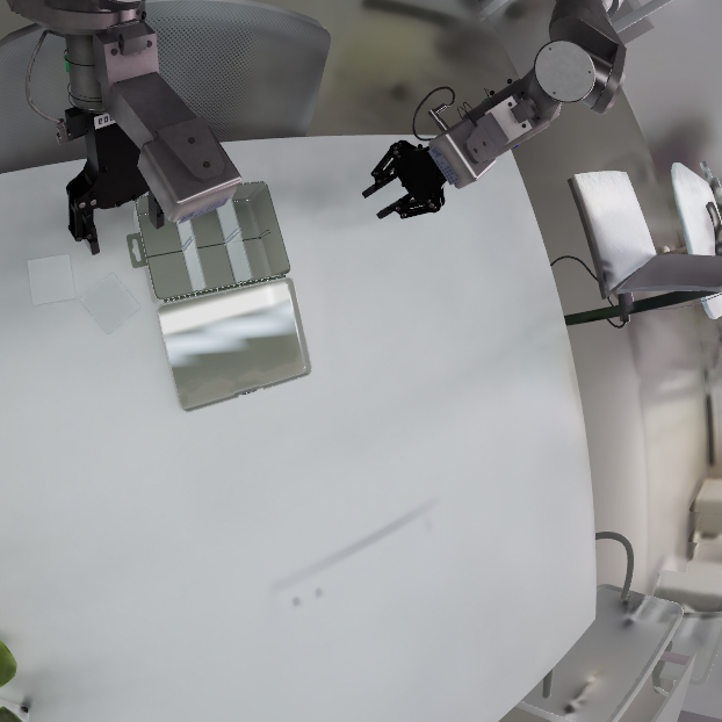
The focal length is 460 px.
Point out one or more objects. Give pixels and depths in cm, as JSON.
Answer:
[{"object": "short clear divider", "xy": [50, 271], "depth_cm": 40.3}]

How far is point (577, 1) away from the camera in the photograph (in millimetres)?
346

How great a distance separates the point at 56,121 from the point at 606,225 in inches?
39.69

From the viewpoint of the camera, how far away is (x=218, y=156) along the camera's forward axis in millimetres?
228

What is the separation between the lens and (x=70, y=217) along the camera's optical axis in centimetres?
32.1

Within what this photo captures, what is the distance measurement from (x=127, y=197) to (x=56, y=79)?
0.20 m

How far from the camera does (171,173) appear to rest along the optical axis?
0.22 meters

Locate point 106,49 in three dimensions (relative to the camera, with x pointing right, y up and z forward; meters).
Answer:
(-0.142, 0.181, 0.193)

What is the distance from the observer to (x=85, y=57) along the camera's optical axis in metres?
0.21

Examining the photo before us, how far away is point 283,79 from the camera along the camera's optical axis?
505 mm

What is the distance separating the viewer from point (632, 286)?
855 millimetres

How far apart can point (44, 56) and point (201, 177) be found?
1.017 feet

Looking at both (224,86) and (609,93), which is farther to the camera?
(224,86)

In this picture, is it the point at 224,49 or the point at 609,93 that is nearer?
the point at 609,93

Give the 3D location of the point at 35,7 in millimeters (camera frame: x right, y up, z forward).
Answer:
(-187, 212, 165)

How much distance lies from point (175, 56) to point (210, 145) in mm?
325

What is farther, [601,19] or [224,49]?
[224,49]

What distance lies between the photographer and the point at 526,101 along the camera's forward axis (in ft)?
1.20
